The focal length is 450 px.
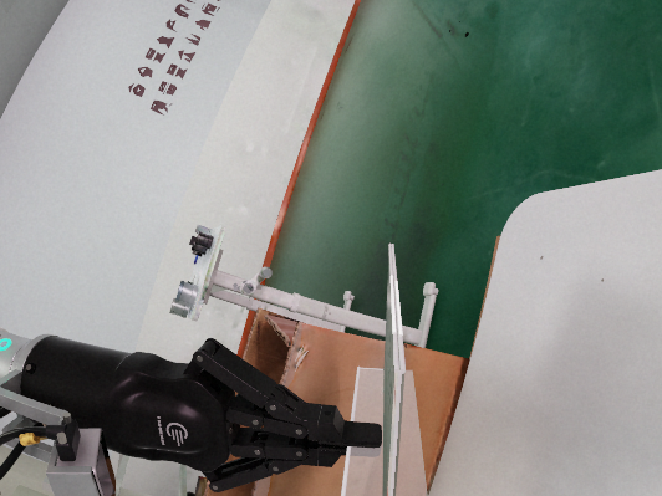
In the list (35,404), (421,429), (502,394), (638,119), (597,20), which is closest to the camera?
(35,404)

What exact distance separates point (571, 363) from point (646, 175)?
185 mm

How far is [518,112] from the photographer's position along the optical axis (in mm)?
1719

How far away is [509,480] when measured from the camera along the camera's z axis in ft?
1.222

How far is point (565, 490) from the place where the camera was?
0.310 metres

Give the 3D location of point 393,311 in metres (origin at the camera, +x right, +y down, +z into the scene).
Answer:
(0.027, 0.027, 0.190)

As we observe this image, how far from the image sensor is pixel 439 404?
49.9cm

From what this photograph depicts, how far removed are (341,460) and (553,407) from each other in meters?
0.228

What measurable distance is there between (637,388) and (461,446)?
0.739 feet

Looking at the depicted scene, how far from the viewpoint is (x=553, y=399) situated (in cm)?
36.2

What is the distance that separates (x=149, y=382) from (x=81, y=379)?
49 millimetres

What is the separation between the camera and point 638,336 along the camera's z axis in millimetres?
298

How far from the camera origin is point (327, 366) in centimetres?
45.4

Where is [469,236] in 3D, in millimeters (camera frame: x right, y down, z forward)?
(576, -43, 1803)

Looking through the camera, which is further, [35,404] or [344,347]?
[344,347]

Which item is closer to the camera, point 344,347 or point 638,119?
point 344,347

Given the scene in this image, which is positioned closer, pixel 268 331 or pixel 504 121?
pixel 268 331

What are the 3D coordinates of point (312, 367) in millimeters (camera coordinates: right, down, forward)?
(-20, 122, 449)

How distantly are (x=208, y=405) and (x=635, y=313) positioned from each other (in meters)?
0.330

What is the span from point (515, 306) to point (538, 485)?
193 mm

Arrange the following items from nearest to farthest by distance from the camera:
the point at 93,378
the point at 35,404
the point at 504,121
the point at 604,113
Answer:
1. the point at 35,404
2. the point at 93,378
3. the point at 604,113
4. the point at 504,121

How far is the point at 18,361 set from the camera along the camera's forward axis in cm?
26.6

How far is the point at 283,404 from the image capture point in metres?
0.255
